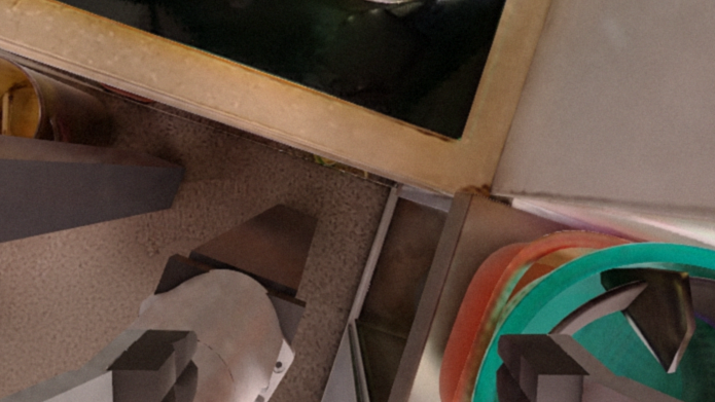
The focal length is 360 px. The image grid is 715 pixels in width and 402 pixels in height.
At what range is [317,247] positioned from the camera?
4.007ft

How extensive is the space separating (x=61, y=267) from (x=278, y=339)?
3.719 ft

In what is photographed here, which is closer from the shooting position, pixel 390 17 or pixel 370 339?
pixel 390 17

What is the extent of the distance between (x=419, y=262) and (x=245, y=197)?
602mm

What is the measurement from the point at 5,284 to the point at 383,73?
1419mm

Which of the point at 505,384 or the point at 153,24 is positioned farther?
the point at 153,24

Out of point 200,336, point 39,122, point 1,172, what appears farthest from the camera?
point 39,122

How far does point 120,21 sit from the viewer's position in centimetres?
40.9

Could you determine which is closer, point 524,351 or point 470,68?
point 524,351

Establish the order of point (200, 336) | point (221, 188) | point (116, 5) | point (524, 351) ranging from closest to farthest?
point (524, 351) → point (200, 336) → point (116, 5) → point (221, 188)

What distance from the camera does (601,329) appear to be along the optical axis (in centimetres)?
37.6

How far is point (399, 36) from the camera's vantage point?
43.6 centimetres

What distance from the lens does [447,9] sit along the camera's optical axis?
438 mm

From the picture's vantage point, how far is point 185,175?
1.173 meters

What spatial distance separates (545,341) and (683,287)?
8.63 inches

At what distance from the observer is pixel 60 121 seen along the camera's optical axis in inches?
35.67

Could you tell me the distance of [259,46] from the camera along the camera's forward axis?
0.424m

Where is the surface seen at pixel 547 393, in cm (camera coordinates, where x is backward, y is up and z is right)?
(-7.2, -3.5, 3.5)

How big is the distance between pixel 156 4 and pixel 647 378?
2.158ft

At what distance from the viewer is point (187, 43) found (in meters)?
0.417

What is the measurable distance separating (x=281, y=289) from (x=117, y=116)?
1.041 metres

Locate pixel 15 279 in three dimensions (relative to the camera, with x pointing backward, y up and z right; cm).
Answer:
(-115.9, -24.1, -108.8)

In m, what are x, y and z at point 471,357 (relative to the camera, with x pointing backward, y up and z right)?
(-0.318, -0.126, 0.093)
